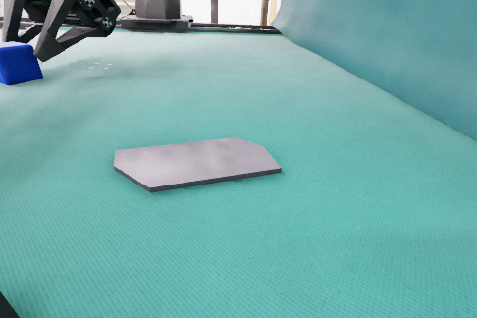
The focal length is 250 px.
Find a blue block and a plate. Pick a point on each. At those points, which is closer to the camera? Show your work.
Blue block: at (23, 69), depth ≈ 29.4 cm
Plate: at (213, 167), depth ≈ 15.8 cm
Comparison: 15.8 < 29.4
Answer: plate
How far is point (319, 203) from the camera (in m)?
0.14
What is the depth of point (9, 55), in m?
0.28
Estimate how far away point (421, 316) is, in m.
0.08
